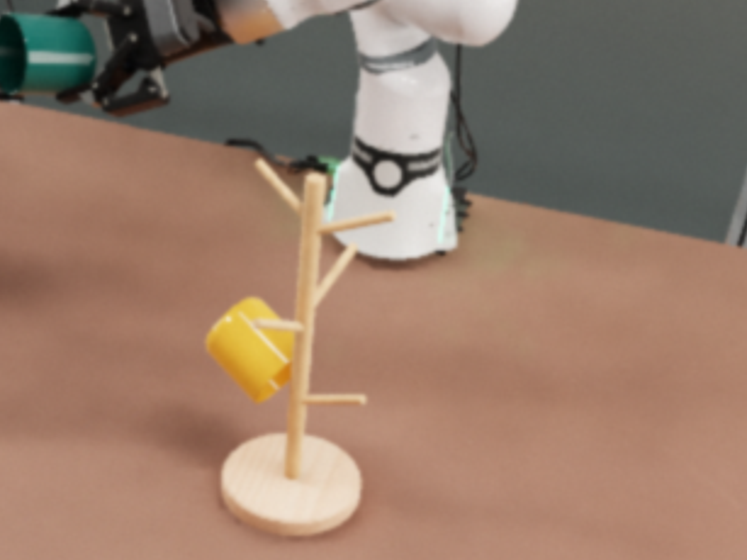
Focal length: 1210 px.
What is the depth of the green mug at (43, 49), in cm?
107.4
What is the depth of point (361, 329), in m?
1.430
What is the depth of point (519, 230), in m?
1.675
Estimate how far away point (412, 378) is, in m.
1.360
